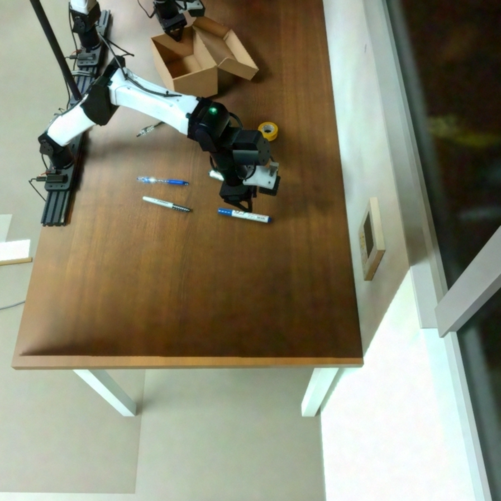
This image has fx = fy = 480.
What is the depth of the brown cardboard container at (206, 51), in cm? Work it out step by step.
True size ≈ 27.2 cm
Opposite edges: (160, 75), (240, 41)
Size in the image = √((240 − 160)² + (75 − 41)²) = 87 px
Depth = focal length × true size ÷ size in the image = 480 × 27.2 ÷ 87 = 150.1 cm
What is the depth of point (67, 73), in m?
1.36
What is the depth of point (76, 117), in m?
1.09
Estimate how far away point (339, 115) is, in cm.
131.9
